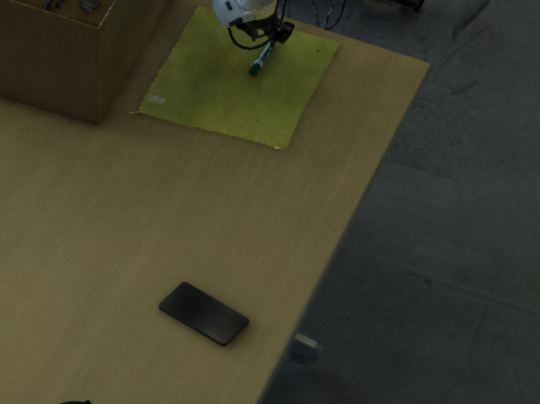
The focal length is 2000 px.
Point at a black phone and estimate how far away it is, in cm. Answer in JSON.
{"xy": [233, 324], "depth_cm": 360.3}
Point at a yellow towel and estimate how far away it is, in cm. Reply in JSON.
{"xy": [199, 72], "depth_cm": 411.3}
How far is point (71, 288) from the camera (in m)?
3.641
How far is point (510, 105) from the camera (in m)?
5.235
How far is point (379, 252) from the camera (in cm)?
479.1
